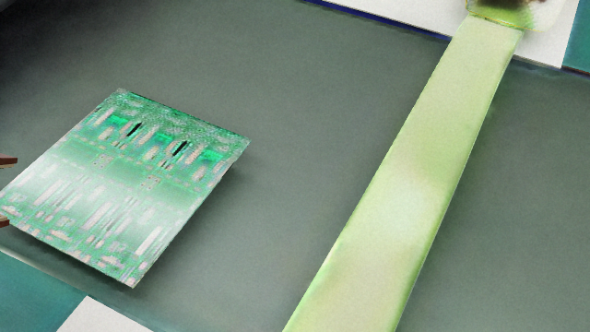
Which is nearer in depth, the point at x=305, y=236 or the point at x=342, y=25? The point at x=305, y=236
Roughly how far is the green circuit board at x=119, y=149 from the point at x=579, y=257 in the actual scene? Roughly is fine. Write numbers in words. Thirty-five centimetres
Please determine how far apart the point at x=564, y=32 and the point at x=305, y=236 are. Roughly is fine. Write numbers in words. Thirty-eight centimetres
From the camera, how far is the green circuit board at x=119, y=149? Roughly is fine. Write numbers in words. Forty-two centimetres
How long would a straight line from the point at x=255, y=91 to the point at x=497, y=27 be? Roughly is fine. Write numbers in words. Twenty-four centimetres
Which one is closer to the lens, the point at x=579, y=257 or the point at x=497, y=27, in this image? The point at x=579, y=257
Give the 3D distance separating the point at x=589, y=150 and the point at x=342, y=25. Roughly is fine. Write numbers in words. Twenty-seven centimetres
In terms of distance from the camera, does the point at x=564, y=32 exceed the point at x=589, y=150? Yes
